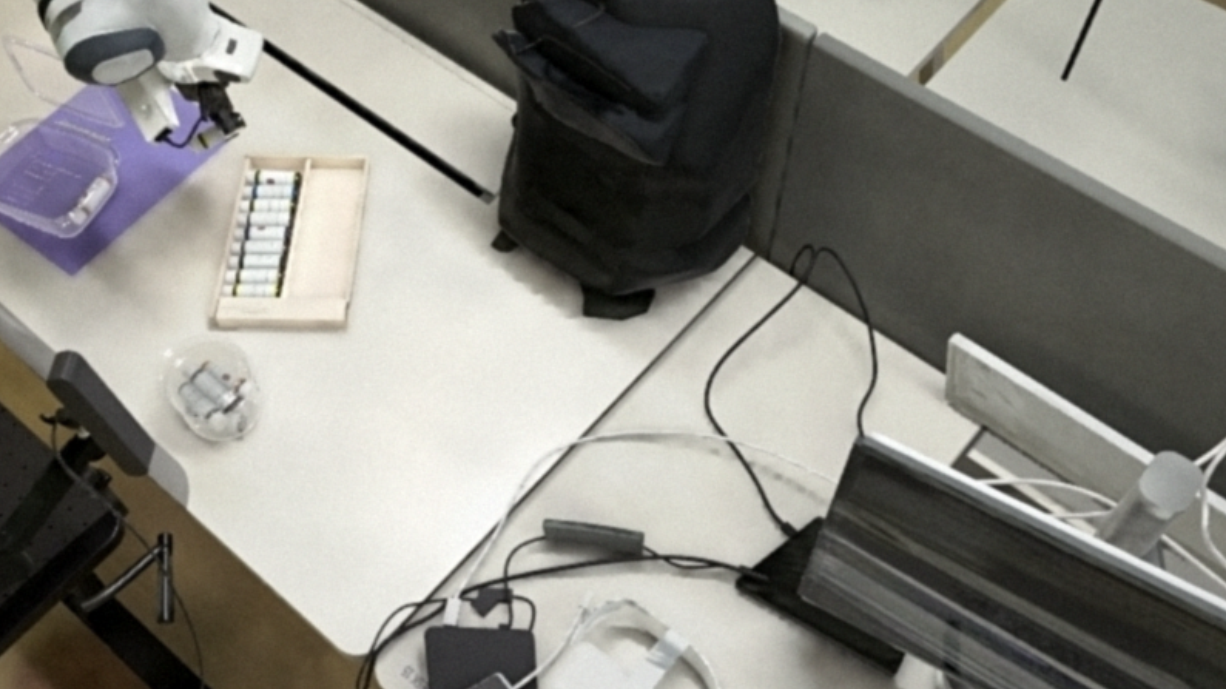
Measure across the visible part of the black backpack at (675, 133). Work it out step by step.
True size ≈ 32.9 cm
Endpoints: (516, 106), (761, 149)
Size in pixels = √((761 - 516)² + (149 - 106)²) = 249 px
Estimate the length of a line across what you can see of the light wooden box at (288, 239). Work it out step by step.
True size ≈ 18.9 cm
Endpoints: (228, 231), (359, 250)
Size in pixels = √((359 - 228)² + (250 - 231)²) = 132 px
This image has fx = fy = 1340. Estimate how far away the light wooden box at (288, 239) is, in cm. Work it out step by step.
Depth = focal length × true size / size in pixels = 1340 × 18.9 / 132 = 191.9 cm
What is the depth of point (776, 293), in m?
1.789
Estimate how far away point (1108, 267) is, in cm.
140.7
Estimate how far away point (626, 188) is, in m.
1.655
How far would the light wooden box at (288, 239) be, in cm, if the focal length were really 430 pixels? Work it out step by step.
Depth = focal length × true size / size in pixels = 430 × 18.9 / 132 = 61.6 cm
